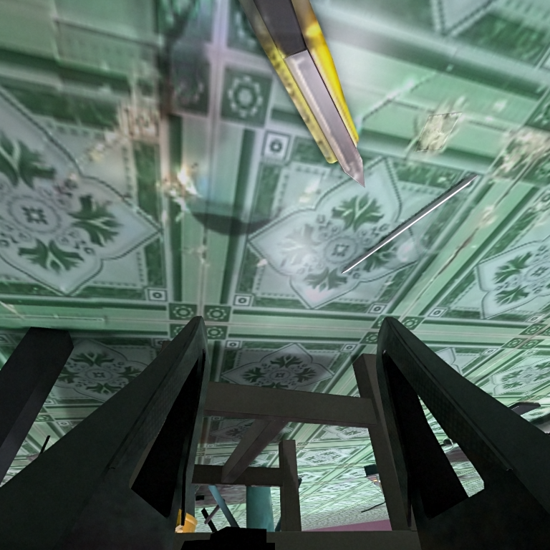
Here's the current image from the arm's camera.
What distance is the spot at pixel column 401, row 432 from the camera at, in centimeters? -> About 10 centimeters.
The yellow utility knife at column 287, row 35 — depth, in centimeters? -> The depth is 17 centimeters.
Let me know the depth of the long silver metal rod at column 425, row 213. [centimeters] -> It's 30 centimeters away.
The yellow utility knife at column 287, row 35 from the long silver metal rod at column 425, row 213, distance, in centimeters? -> Approximately 21 centimeters.
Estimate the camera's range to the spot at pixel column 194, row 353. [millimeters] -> The camera is 95 millimeters from the spot at pixel column 194, row 353.
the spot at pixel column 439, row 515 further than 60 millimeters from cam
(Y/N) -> Y.
